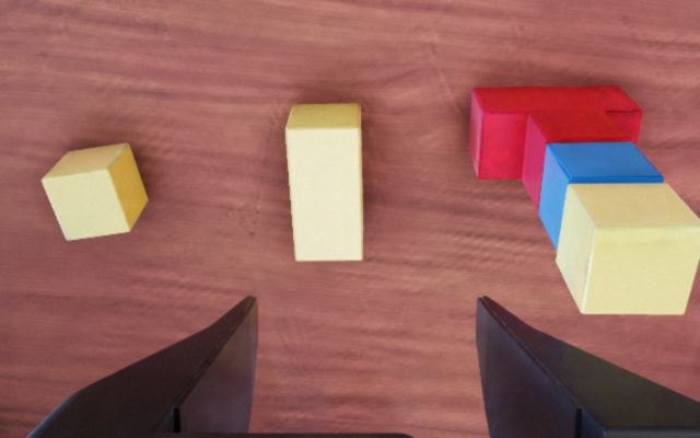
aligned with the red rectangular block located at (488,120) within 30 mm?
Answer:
Nope
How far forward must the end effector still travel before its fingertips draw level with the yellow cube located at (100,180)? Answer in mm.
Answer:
Only counting the approach direction, the yellow cube located at (100,180) is forward of the fingertip plane by 108 mm.
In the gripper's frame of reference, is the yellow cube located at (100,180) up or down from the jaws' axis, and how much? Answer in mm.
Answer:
The up/down offset of the yellow cube located at (100,180) from the tool axis, in the gripper's own frame, is 26 mm up.
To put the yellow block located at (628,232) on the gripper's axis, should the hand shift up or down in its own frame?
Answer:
In the gripper's own frame, the vertical direction toward the yellow block located at (628,232) is up.
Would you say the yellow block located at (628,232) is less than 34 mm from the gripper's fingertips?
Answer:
Nope
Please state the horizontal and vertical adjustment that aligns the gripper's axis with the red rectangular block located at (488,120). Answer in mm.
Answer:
The alignment correction needed for the red rectangular block located at (488,120) in gripper coordinates is 49 mm right and 50 mm up.
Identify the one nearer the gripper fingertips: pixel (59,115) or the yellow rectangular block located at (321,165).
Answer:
Measured against pixel (59,115) and the yellow rectangular block located at (321,165), the gripper tips sit closer to the yellow rectangular block located at (321,165).
